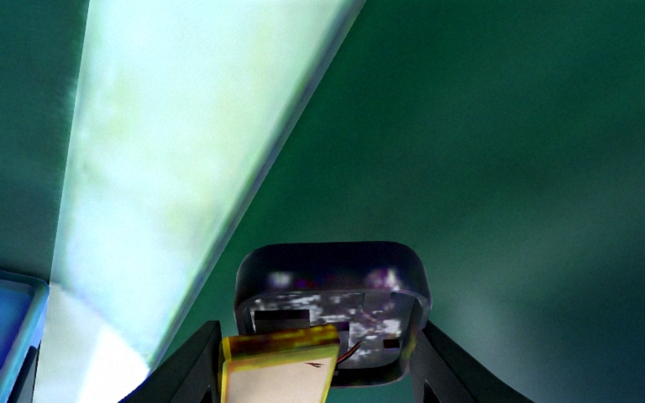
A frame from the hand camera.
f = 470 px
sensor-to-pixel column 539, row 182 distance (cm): 13.0
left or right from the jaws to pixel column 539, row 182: right
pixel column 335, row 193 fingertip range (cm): 3.9
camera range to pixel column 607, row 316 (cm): 18.7
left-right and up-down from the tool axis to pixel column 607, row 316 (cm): right: 11.7, then down: 4.5
